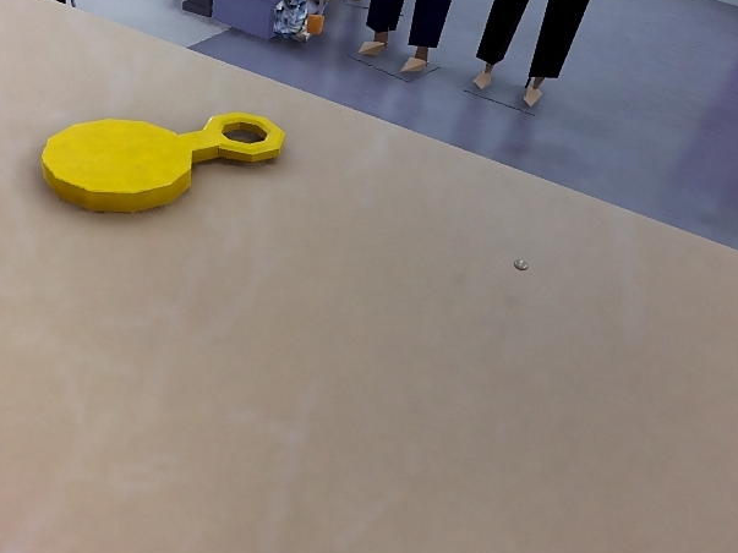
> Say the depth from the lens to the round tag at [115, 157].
14.8 centimeters.
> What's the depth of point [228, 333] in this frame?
12.1 centimeters.
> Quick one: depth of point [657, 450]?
12.2 centimeters.
